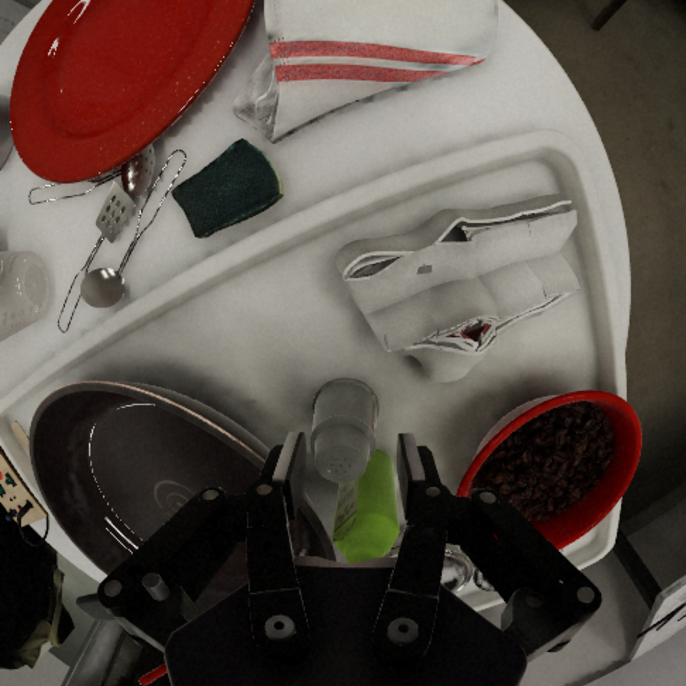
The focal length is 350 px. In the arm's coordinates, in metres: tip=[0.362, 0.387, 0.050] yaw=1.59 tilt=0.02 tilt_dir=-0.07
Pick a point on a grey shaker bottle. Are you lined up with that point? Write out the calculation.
Grey shaker bottle: pixel (349, 415)
Where the gripper would land: (355, 372)
Error right in the picture ≈ -0.003 m
Error up in the picture ≈ -0.008 m
Picture right, in the arm's axes = (cos(yaw), sin(yaw)) = (cos(1.59), sin(1.59)) = (-0.019, 1.000)
Picture up, in the arm's axes = (-sin(yaw), cos(yaw)) = (-1.000, -0.019)
Move = error right * picture right + error up * picture up = -0.003 * (-0.019, 1.000) + (-0.008) * (-1.000, -0.019) = (0.008, -0.003) m
New position = tip + move = (0.362, 0.387) + (0.008, -0.003) = (0.370, 0.384) m
Distance to move = sqrt(0.008^2 + (-0.003)^2) = 0.009 m
Lined up (within 0.02 m)? 0.009 < 0.02, so yes
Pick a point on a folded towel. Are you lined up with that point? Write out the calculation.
Folded towel: pixel (414, 302)
Where the gripper would land: (355, 372)
Error right in the picture ≈ 0.034 m
Error up in the picture ≈ 0.055 m
Picture right, in the arm's axes = (cos(yaw), sin(yaw)) = (cos(1.59), sin(1.59)) = (-0.019, 1.000)
Picture up, in the arm's axes = (-sin(yaw), cos(yaw)) = (-1.000, -0.019)
Move = error right * picture right + error up * picture up = 0.034 * (-0.019, 1.000) + 0.055 * (-1.000, -0.019) = (-0.056, 0.033) m
New position = tip + move = (0.362, 0.387) + (-0.056, 0.033) = (0.306, 0.420) m
Distance to move = sqrt((-0.056)^2 + 0.033^2) = 0.065 m
Lined up (within 0.02 m)? 0.065 >= 0.02, so no
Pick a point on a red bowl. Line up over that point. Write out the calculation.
Red bowl: pixel (616, 480)
Where the gripper would land: (355, 372)
Error right in the picture ≈ 0.218 m
Error up in the picture ≈ -0.085 m
Picture right, in the arm's axes = (cos(yaw), sin(yaw)) = (cos(1.59), sin(1.59)) = (-0.019, 1.000)
Picture up, in the arm's axes = (-sin(yaw), cos(yaw)) = (-1.000, -0.019)
Move = error right * picture right + error up * picture up = 0.218 * (-0.019, 1.000) + (-0.085) * (-1.000, -0.019) = (0.081, 0.220) m
New position = tip + move = (0.362, 0.387) + (0.081, 0.220) = (0.443, 0.607) m
Distance to move = sqrt(0.081^2 + 0.220^2) = 0.234 m
Already lined up (within 0.02 m)? 0.234 >= 0.02, so no
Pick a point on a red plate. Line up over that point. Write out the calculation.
Red plate: pixel (107, 43)
Where the gripper would land: (355, 372)
Error right in the picture ≈ -0.207 m
Error up in the picture ≈ 0.283 m
Picture right, in the arm's axes = (cos(yaw), sin(yaw)) = (cos(1.59), sin(1.59)) = (-0.019, 1.000)
Picture up, in the arm's axes = (-sin(yaw), cos(yaw)) = (-1.000, -0.019)
Move = error right * picture right + error up * picture up = -0.207 * (-0.019, 1.000) + 0.283 * (-1.000, -0.019) = (-0.279, -0.212) m
New position = tip + move = (0.362, 0.387) + (-0.279, -0.212) = (0.083, 0.175) m
Distance to move = sqrt((-0.279)^2 + (-0.212)^2) = 0.350 m
Already lined up (within 0.02 m)? 0.350 >= 0.02, so no
